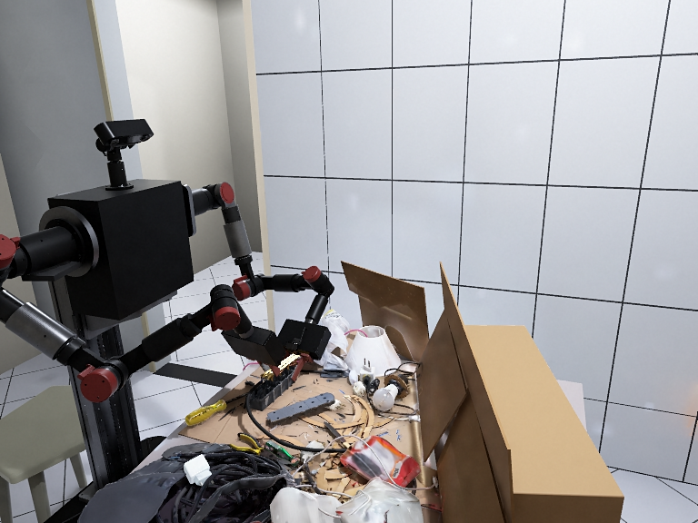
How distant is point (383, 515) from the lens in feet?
2.83

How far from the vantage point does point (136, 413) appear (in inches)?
102.98

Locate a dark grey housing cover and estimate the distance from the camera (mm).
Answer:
(309,407), 1254 mm

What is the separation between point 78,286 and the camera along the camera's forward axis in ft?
4.11

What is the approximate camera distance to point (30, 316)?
40.09 inches

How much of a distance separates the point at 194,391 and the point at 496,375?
2.17 metres

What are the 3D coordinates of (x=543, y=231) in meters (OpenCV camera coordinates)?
(0.753, -0.118, 1.956)

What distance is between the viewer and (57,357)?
1026 mm

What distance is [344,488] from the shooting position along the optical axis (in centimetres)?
101.6

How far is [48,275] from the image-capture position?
42.34 inches

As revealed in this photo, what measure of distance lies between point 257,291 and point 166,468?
0.71 metres

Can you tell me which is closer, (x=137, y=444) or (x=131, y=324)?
(x=137, y=444)

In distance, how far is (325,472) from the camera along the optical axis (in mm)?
1052

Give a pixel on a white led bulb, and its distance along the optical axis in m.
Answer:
[384,400], 1.247 m

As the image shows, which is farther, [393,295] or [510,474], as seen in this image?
[393,295]

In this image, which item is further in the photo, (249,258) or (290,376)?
(249,258)

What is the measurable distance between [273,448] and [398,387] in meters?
0.36

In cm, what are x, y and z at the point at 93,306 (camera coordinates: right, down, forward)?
(-63.8, 11.2, 125.6)

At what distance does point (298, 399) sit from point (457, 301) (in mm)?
1052
